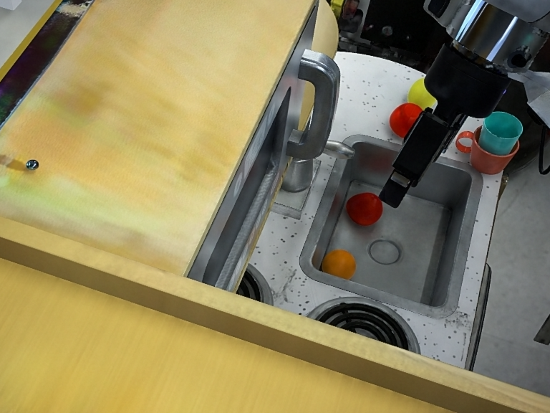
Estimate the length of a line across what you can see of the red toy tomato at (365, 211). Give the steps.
Actual size ≈ 4.4 cm
Edges: (357, 194), (372, 224)
Apparent size = √((372 − 357)² + (224 − 194)²) = 34 px
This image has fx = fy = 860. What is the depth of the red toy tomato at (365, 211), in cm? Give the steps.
Depth = focal length × actual size ÷ apparent size = 860 × 4.4 ÷ 34 = 111.3 cm
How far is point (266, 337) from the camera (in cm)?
41.7
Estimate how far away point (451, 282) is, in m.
0.995
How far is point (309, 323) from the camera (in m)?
0.411
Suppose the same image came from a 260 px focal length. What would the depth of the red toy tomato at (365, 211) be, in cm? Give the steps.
Depth = focal length × actual size ÷ apparent size = 260 × 4.4 ÷ 34 = 33.6 cm
